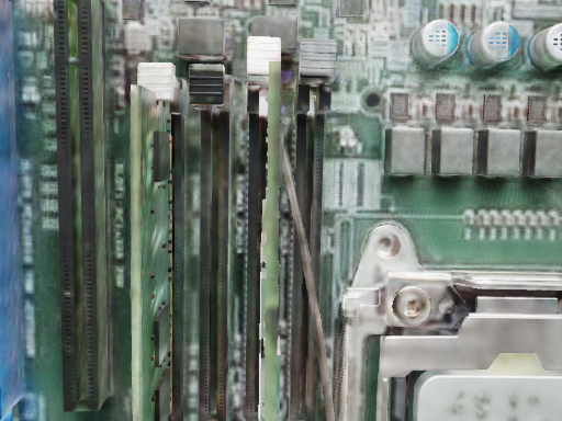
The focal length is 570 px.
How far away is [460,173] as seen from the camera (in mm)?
122

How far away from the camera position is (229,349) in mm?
132

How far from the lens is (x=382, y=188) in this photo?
0.423 feet

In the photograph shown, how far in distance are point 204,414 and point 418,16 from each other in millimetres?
100

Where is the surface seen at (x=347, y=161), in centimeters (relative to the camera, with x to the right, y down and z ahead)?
(1.5, -1.1, 12.8)

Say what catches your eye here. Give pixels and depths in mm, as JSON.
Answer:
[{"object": "installed ram stick", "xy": [144, 260], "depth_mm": 98}, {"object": "green ram stick", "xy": [267, 276], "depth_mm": 77}]

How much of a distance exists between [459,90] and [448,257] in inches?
1.48

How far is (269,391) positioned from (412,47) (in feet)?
0.271

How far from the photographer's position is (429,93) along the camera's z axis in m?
0.127

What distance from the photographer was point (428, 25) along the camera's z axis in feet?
0.385

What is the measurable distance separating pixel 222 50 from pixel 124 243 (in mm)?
48

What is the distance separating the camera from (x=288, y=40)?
0.120m

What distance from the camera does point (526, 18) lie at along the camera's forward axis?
12.6cm

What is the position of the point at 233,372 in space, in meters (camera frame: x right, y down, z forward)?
(-0.011, 0.038, 0.133)

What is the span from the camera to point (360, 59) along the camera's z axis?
0.413ft
